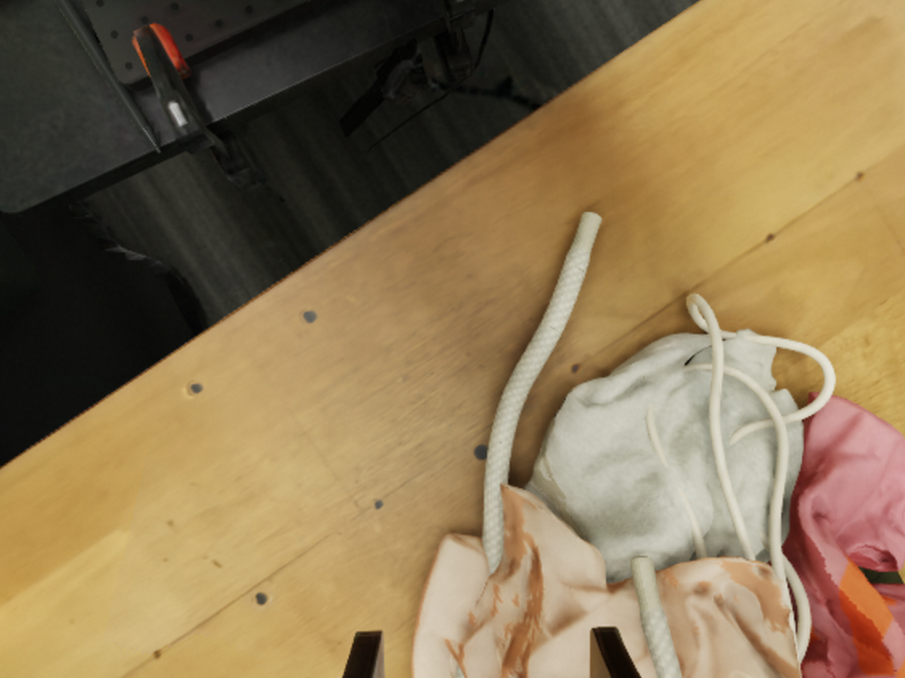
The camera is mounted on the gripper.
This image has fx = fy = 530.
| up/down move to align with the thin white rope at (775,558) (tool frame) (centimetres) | down by 2.6 |
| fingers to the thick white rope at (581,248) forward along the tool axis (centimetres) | 17.1 |
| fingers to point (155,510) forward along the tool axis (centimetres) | 16.8 |
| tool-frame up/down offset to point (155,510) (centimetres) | down by 2.3 |
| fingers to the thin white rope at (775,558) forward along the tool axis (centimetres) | 11.3 |
